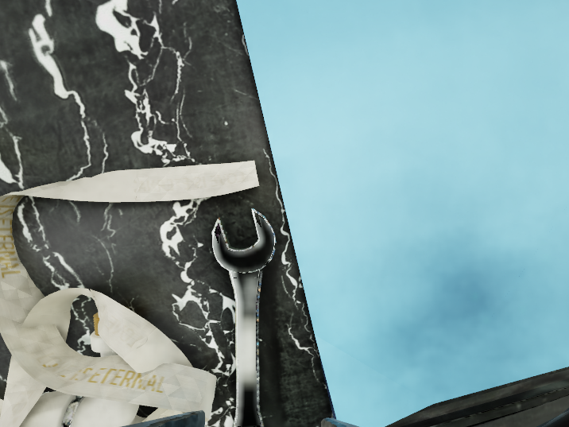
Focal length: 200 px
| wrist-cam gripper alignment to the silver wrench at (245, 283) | 0.02 metres to the left, 0.03 metres up |
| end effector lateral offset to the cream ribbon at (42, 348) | 0.15 metres to the left |
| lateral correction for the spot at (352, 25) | Right |
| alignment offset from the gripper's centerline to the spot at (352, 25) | 0.06 metres to the right, 0.22 metres up |
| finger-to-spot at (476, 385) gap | 0.21 metres |
